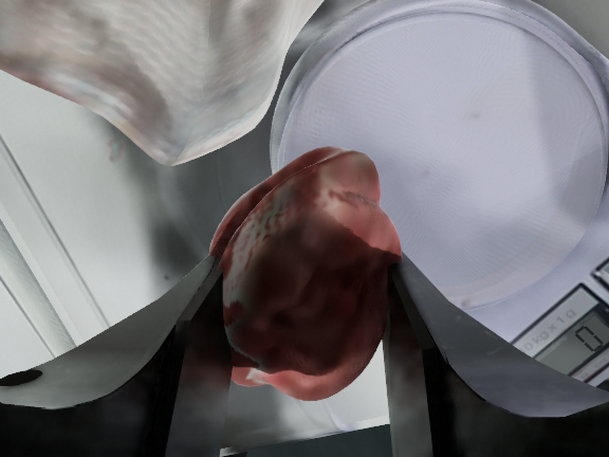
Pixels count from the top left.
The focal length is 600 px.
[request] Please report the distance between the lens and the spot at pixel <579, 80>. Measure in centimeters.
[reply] Around 24.2 cm.
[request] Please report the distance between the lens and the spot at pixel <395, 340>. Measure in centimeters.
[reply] Around 12.1 cm.
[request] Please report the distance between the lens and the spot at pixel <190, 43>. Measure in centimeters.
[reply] Around 25.4 cm.
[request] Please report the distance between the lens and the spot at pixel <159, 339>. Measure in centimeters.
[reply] Around 9.3 cm.
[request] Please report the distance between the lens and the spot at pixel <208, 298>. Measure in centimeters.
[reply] Around 11.0 cm.
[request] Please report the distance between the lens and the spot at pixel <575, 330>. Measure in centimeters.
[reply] Around 30.3 cm.
